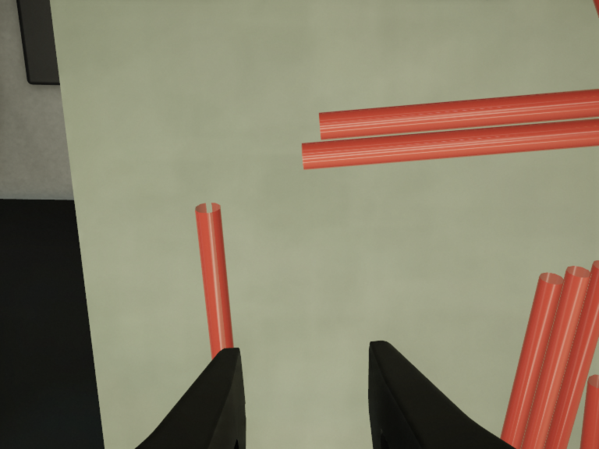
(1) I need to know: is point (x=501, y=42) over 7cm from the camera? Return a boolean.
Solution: true
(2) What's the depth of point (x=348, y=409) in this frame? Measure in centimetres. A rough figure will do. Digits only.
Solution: 18
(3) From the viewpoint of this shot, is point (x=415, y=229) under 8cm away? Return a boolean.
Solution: false
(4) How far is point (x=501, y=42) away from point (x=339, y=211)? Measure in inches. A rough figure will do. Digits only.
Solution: 2
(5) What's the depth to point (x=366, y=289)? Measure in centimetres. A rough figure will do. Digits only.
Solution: 16
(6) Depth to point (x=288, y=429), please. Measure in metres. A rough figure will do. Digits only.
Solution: 0.18
